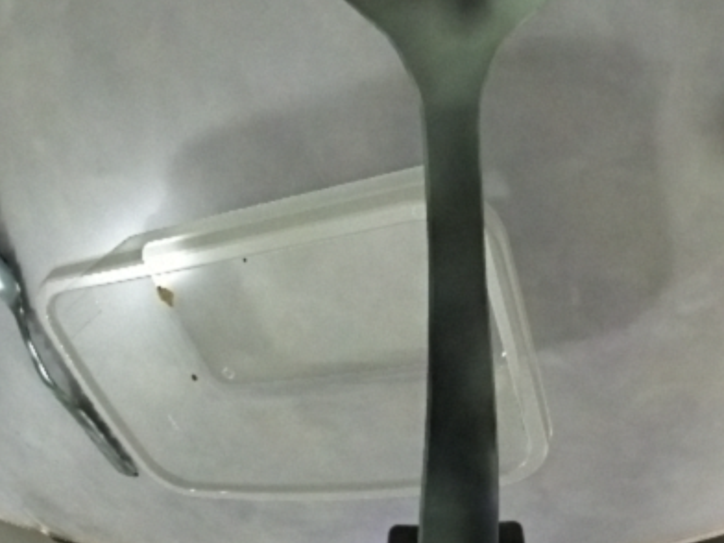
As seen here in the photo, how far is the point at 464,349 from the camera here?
65mm

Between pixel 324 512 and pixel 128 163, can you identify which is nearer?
pixel 128 163

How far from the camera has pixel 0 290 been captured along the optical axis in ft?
0.785

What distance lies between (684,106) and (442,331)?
12.4cm

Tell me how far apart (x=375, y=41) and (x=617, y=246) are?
10.2 cm

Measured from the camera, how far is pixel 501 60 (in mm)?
141

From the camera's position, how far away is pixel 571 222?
16.3cm

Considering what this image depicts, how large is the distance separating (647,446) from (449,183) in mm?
209

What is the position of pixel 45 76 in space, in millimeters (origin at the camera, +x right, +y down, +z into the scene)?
(-125, -68, 175)

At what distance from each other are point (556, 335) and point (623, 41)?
106 millimetres

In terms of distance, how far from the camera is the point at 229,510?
29.7 cm

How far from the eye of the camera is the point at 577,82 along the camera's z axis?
14.0 cm

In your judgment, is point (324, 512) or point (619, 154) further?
point (324, 512)

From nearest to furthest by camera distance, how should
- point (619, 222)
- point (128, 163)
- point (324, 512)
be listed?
point (619, 222) < point (128, 163) < point (324, 512)

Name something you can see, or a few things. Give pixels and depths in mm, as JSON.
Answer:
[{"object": "fork", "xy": [10, 296], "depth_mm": 239}]

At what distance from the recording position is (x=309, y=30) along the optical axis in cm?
14.8

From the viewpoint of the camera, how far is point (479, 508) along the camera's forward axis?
7.4cm

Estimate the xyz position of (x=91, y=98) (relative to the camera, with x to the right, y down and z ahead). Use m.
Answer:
(-0.102, -0.058, 0.175)
